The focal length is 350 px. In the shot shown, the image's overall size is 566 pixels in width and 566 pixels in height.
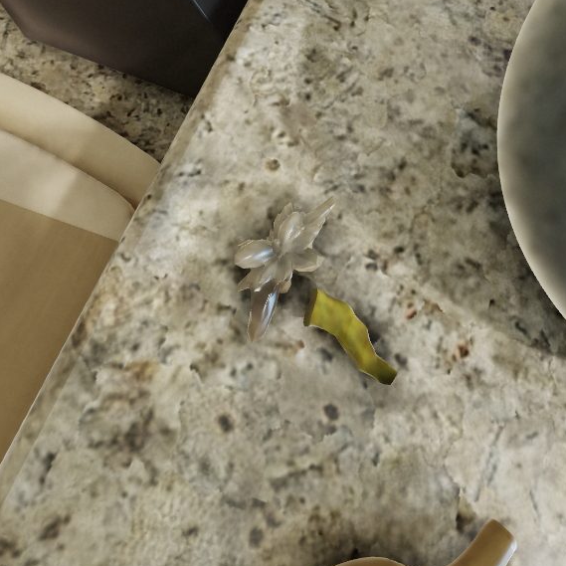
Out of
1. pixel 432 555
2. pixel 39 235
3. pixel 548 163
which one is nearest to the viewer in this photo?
pixel 548 163

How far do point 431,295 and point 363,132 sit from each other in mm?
69

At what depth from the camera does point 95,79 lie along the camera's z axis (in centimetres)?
25.3

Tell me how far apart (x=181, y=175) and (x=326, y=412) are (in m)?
0.098

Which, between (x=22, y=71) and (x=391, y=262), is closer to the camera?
(x=391, y=262)

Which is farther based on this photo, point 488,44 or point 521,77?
point 488,44

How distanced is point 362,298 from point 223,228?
0.057 meters

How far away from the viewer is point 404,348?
12.3cm

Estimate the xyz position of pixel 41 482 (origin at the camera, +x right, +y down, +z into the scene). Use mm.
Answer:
(-71, 58, 114)

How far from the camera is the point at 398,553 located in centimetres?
11.5

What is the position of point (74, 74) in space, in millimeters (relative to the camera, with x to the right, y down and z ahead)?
(-156, -158, 253)

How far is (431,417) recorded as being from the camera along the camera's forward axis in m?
0.120

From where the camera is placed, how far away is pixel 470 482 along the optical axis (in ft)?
0.388

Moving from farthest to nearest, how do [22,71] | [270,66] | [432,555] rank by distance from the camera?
1. [22,71]
2. [270,66]
3. [432,555]

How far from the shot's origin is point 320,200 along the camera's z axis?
129 mm

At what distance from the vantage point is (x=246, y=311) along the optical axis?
0.123m

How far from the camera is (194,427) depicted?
0.386 ft

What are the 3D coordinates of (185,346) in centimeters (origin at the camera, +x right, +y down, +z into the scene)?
(-3.2, 2.0, 12.1)

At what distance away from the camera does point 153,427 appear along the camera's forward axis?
0.117m

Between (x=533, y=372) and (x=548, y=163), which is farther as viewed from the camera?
(x=533, y=372)

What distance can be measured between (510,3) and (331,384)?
191 mm

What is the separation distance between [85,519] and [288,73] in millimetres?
169

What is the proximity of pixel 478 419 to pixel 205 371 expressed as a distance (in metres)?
0.094
